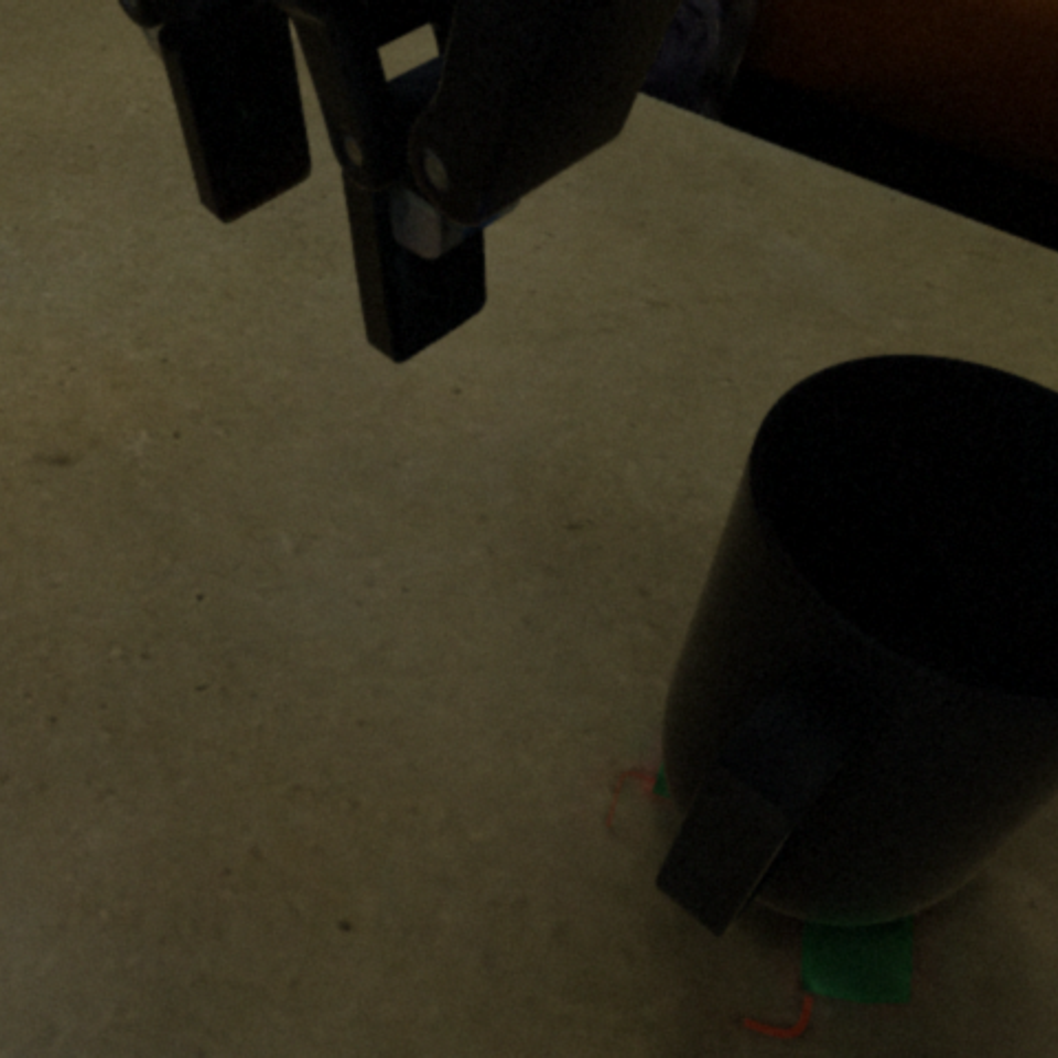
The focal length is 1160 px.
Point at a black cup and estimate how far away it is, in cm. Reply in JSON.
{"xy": [893, 574], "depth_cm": 27.4}
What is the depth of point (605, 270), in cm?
41.6
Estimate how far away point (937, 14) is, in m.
1.452
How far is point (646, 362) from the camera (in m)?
0.385
